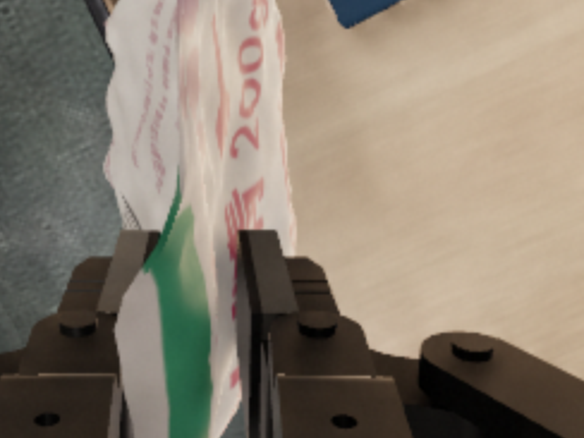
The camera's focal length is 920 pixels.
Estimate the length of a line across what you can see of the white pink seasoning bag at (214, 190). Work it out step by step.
Real size: about 3.8 cm
Edges: (117, 197), (289, 186)
Size in pixels = sqrt((289 - 117)^2 + (197 - 186)^2) = 172 px
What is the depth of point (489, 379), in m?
0.105
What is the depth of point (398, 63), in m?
0.304
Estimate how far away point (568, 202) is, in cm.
31.8
